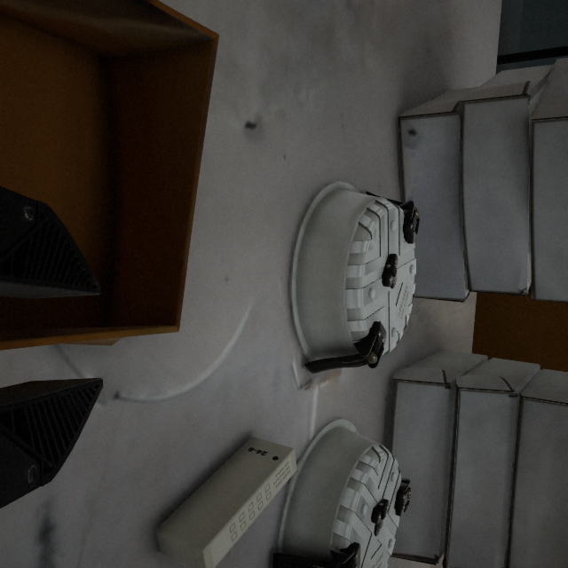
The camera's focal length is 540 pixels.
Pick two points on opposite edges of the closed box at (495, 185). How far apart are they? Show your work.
True size ≈ 25.5 cm
Edge pixels: (484, 292), (508, 70)
Size in pixels = √((508 − 484)² + (292 − 70)²) = 223 px
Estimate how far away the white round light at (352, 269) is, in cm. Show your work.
True size ≈ 14.2 cm
Edge pixels: (346, 367), (358, 190)
Size in pixels = √((358 − 346)² + (367 − 190)²) = 177 px
Distance from the camera = focal length × true size ÷ size in pixels = 540 × 14.2 ÷ 177 = 43.3 cm
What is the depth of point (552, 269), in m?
0.557
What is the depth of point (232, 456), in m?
0.357
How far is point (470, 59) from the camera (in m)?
0.788
